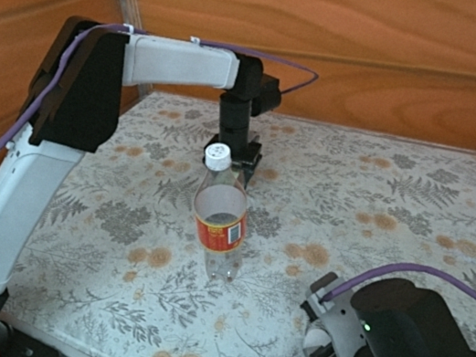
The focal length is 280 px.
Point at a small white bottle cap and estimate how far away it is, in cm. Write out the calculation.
Location: (220, 153)
Opposite edges: (205, 156), (230, 156)
Size in the image = 230 - 205 = 25 px
Actual size ≈ 2.8 cm
Distance = focal length × actual size / size in the image = 280 × 2.8 / 25 = 31.4 cm
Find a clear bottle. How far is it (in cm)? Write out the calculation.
Location: (222, 202)
Opposite edges: (195, 220), (245, 220)
Size in the image = 245 - 195 = 50 px
Actual size ≈ 6.6 cm
Distance = focal length × actual size / size in the image = 280 × 6.6 / 50 = 37.0 cm
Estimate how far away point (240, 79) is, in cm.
43.7
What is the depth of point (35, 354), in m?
0.370
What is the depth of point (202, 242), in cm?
39.5
